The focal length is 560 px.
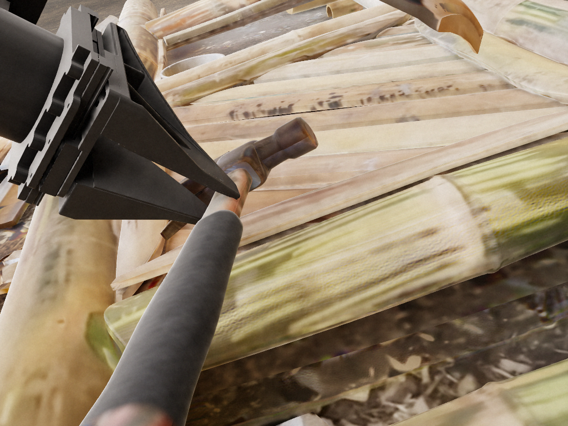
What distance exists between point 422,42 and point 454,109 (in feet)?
0.631

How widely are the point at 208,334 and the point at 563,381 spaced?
0.132 metres

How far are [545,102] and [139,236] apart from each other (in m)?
0.320

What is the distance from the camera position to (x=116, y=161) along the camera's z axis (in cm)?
29.6

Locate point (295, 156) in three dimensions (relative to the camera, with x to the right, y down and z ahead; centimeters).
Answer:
(0.7, -3.6, 35.2)

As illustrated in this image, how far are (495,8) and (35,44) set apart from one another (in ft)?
1.602

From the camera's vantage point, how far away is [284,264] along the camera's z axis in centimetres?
32.0

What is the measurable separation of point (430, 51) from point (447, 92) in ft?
0.340

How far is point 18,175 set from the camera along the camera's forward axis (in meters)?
0.262

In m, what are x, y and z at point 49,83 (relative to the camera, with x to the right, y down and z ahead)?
(-0.108, -0.060, 0.258)

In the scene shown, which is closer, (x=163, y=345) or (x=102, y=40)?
(x=163, y=345)

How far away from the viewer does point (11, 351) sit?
12.20 inches

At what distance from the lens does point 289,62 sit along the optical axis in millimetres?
673

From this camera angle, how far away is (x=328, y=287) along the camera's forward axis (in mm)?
313

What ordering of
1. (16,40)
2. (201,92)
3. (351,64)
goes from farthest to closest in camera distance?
(201,92) > (351,64) > (16,40)

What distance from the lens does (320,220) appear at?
0.392 m

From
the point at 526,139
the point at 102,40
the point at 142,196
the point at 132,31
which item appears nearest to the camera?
the point at 142,196

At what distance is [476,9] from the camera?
61.5 cm

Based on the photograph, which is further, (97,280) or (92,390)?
(97,280)

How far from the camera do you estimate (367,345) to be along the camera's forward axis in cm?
39.8

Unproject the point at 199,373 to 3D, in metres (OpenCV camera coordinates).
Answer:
(-0.027, 0.051, 0.178)

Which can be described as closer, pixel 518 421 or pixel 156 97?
pixel 518 421

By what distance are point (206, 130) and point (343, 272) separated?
316mm
